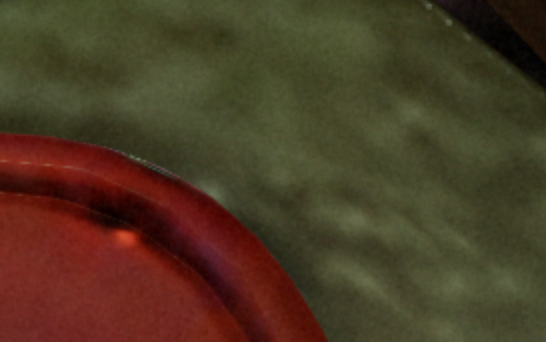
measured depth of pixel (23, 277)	27.0cm.
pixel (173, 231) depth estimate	27.3cm.
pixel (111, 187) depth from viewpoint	27.6cm.
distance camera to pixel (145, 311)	26.7cm.
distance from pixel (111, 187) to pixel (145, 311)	2.0cm.
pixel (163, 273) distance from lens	27.0cm.
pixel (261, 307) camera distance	26.4cm.
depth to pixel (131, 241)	27.3cm.
